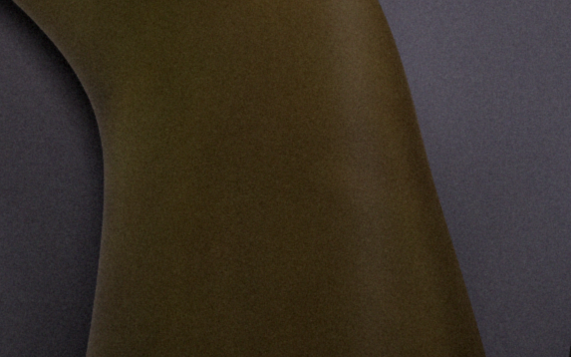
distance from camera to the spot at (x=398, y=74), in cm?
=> 9.3 cm
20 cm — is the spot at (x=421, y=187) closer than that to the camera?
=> Yes
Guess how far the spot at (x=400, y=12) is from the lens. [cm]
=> 16.5 cm
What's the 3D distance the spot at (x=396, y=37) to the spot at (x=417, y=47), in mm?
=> 4 mm
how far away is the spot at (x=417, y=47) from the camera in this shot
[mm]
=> 160 mm
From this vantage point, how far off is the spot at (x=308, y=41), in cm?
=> 9.1 cm
